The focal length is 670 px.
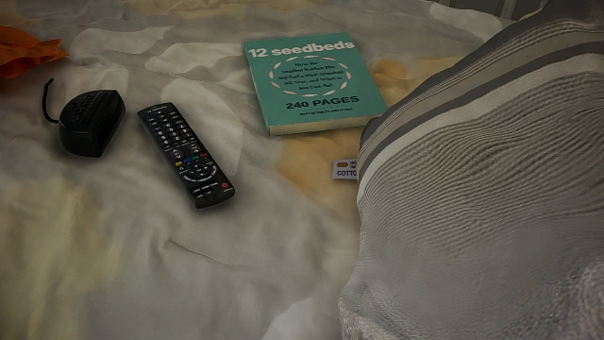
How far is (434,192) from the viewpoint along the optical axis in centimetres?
58.5

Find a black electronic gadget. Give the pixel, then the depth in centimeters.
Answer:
[99, 125], 82.8 centimeters

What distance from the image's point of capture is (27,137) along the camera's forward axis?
844mm

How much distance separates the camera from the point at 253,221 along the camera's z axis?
75.7cm

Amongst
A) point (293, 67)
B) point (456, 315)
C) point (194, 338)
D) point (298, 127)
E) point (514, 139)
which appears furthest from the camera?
point (293, 67)

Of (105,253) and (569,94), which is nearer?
(569,94)

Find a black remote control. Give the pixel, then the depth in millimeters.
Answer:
(159, 127), 852 millimeters

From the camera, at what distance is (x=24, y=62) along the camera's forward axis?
0.926 meters

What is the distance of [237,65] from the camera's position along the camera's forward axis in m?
0.997

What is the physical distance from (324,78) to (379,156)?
0.907 ft

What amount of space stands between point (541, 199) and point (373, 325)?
156 millimetres

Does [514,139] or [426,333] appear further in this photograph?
[514,139]

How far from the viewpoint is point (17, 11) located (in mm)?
1078

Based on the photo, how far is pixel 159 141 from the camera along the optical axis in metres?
0.832

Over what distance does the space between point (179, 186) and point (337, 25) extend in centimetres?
45.5

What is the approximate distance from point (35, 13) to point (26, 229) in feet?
1.622

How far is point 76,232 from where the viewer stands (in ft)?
2.329

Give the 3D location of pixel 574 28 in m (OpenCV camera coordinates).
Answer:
(0.272, -0.141, 0.664)

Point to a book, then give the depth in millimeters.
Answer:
[308,97], 920 millimeters

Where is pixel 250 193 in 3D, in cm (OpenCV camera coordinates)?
(-6.1, 2.8, 79.3)

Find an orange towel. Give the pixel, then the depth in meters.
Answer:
(13, 44), 0.950 meters
